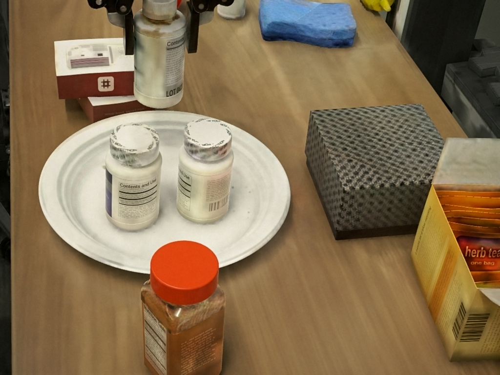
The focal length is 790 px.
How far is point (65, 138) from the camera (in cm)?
76.7
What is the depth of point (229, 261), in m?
0.627
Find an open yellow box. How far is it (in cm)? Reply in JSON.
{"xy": [436, 264], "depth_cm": 61.3}
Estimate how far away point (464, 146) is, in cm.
62.7
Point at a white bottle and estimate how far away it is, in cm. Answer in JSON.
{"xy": [160, 71], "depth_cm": 64.0}
